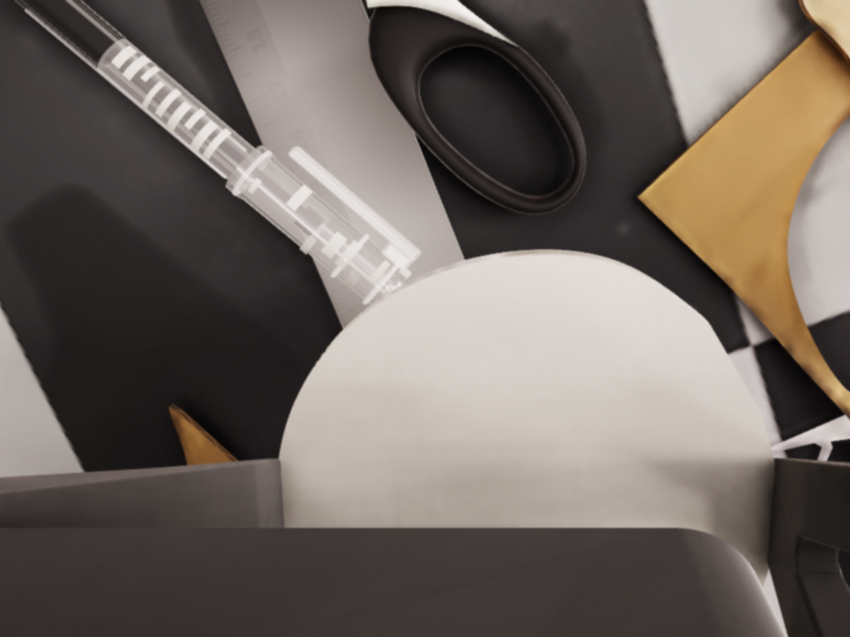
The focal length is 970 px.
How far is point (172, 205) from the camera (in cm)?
19.4
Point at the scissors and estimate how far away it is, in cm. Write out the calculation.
Pixel: (412, 23)
Opposite edges: (423, 142), (522, 48)
Apparent size = sqrt((522 - 423)^2 + (142 - 48)^2) = 137 px
Real size: about 2.5 cm
Depth = focal length * real size / apparent size = 970 * 2.5 / 137 = 17.7 cm
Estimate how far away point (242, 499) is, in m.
0.119
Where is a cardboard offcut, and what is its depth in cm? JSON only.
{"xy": [734, 157], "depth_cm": 18.9}
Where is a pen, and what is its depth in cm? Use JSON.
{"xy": [200, 123], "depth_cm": 18.0}
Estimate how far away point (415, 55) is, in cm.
17.7
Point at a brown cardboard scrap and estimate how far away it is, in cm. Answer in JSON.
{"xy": [195, 443], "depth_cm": 20.1}
